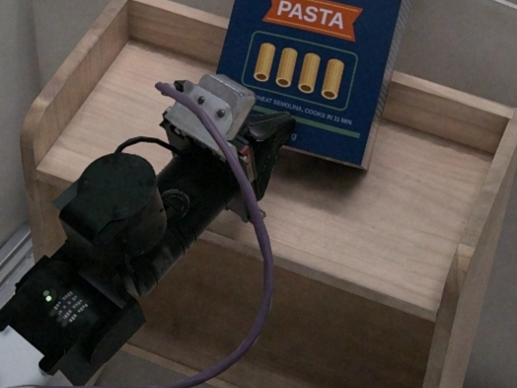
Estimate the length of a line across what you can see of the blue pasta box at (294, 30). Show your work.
Physical span ≈ 14.7 cm
Endpoints: (230, 15), (397, 56)
Span in pixels = √((397 - 230)² + (56 - 15)²) = 172 px
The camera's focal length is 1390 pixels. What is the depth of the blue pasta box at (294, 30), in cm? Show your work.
Distance = focal length × physical span / span in pixels = 1390 × 14.7 / 172 = 118.8 cm
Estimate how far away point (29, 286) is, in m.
1.032
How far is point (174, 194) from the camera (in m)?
1.034
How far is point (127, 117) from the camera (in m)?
1.274
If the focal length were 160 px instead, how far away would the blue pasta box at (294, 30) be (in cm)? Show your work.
Distance = focal length × physical span / span in pixels = 160 × 14.7 / 172 = 13.7 cm
